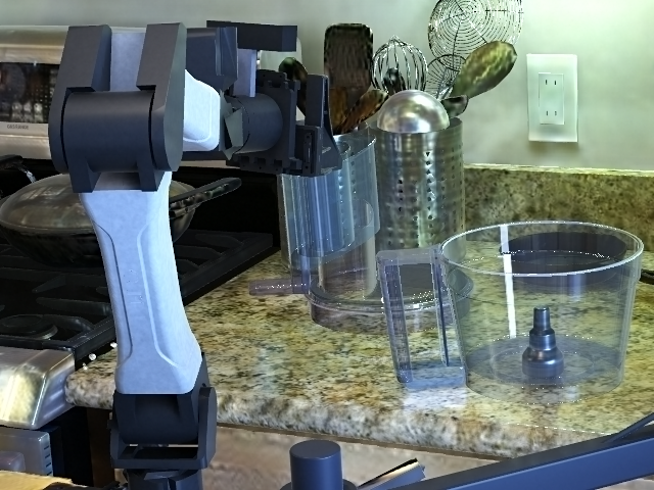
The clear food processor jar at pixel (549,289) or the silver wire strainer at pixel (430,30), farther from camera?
The silver wire strainer.
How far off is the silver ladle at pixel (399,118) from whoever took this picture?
7 feet.
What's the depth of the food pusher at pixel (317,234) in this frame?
6 feet.
